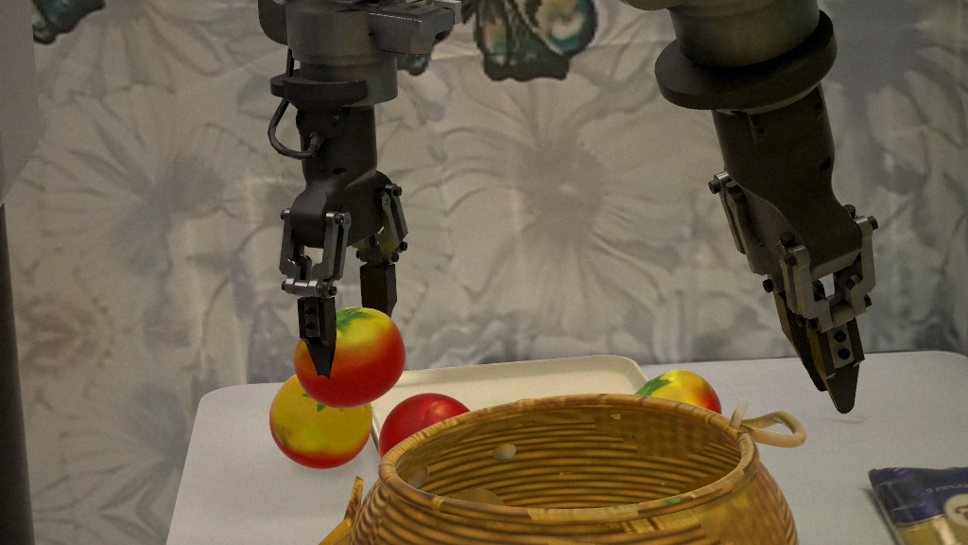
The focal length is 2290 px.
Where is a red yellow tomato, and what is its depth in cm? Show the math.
Pixel: (364, 338)
Opposite edges: (306, 393), (396, 325)
Apparent size = sqrt((396 - 306)^2 + (393 - 325)^2) = 113 px
True size ≈ 7.4 cm
Depth = focal length * true size / apparent size = 2290 * 7.4 / 113 = 150.0 cm
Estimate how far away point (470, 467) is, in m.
1.346
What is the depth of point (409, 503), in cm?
118.3
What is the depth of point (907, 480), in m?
1.497
